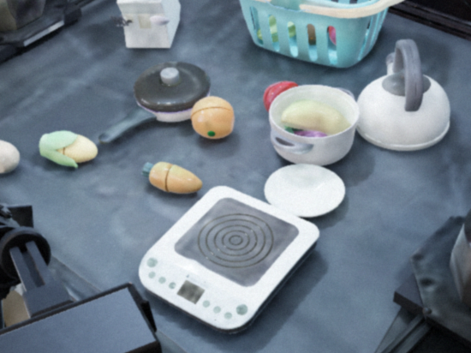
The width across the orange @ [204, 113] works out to 60 mm.
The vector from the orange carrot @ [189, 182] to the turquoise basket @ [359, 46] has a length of 361 mm.
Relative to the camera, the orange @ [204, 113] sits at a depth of 1104 mm.
